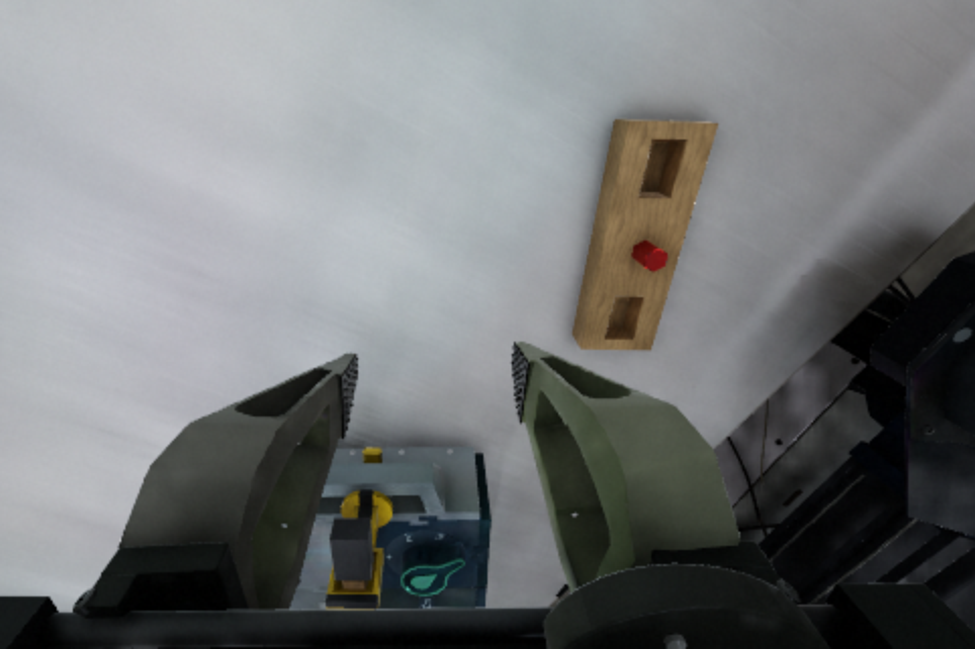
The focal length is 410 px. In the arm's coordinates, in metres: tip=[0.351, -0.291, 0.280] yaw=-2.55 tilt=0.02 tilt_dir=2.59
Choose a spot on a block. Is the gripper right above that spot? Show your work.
Block: pixel (662, 187)
Going straight down, the gripper lands at: (432, 216)
Offset right in the picture ~ 0.179 m
Offset up in the picture ~ 0.027 m
Picture right, in the arm's axes = (cos(yaw), sin(yaw)) = (cos(-2.55), sin(-2.55)) = (-0.830, -0.558)
Picture up, in the arm's axes = (-sin(yaw), cos(yaw)) = (0.558, -0.830)
Move = offset right * picture right + offset up * picture up = 0.179 * (-0.830, -0.558) + 0.027 * (0.558, -0.830) = (-0.134, -0.122) m
New position = tip + move = (0.351, -0.291) + (-0.134, -0.122) = (0.217, -0.413) m
Distance to move = sqrt((-0.134)**2 + (-0.122)**2) = 0.181 m
Lined up (within 0.02 m)? 0.181 >= 0.02, so no
